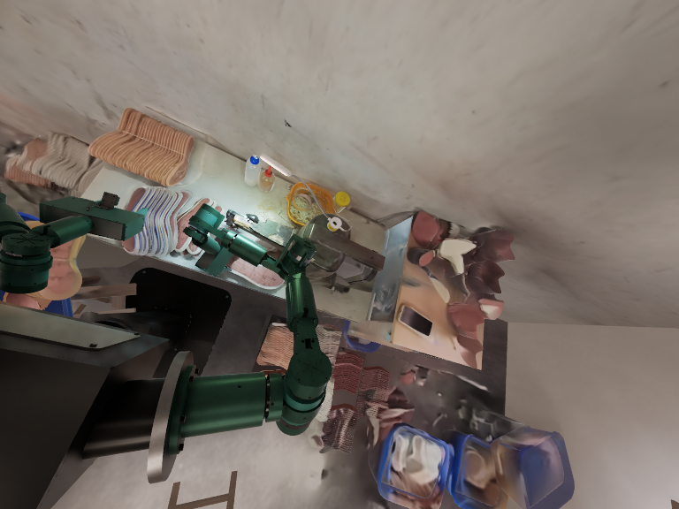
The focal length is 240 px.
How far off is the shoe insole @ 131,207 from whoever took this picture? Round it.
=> Relative to the camera, the shoe insole @ 131,207 sits at a depth of 0.84 m.
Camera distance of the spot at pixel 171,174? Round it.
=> The depth of the spot at pixel 171,174 is 0.88 m.
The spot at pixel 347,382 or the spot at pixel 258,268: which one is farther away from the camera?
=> Given the spot at pixel 347,382 and the spot at pixel 258,268, the farther one from the lens is the spot at pixel 347,382.
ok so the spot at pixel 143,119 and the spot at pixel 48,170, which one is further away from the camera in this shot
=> From the camera's viewpoint, the farther of the spot at pixel 143,119 and the spot at pixel 48,170 is the spot at pixel 48,170.
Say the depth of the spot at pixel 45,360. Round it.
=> Along the camera's viewing axis, the spot at pixel 45,360 is 0.26 m out.
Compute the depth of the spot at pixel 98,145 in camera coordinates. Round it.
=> The spot at pixel 98,145 is at a depth of 0.81 m.
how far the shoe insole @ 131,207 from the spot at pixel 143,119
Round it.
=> From the shoe insole @ 131,207 to the spot at pixel 143,119 it is 0.35 m.
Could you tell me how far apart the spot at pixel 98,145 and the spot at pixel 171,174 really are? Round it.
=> The segment joining the spot at pixel 98,145 and the spot at pixel 171,174 has a length of 0.23 m.
